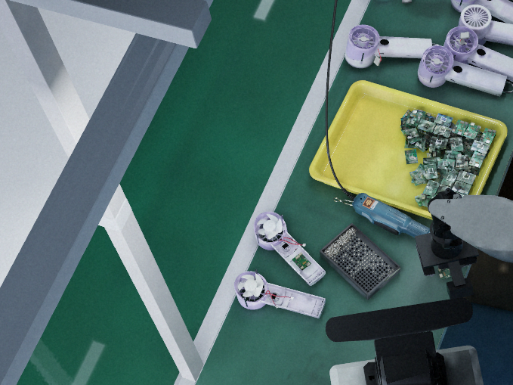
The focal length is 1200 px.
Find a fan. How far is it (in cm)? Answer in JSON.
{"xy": [498, 63], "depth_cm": 242.8}
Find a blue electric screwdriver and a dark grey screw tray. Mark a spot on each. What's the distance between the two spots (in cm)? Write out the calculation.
Blue electric screwdriver: at (378, 213), depth ≈ 233.7 cm
Dark grey screw tray: at (360, 256), depth ≈ 232.9 cm
Gap in the image plane ≈ 9.1 cm
Depth gap = 233.7 − 232.9 = 0.8 cm
Total distance = √(gap in the image plane² + depth gap²) = √(9.1² + 0.8²) = 9.1 cm
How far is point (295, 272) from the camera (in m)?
2.349
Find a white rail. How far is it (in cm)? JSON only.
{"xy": [301, 134], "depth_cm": 248.3}
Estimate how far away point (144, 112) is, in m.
1.195
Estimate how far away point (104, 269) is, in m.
2.428
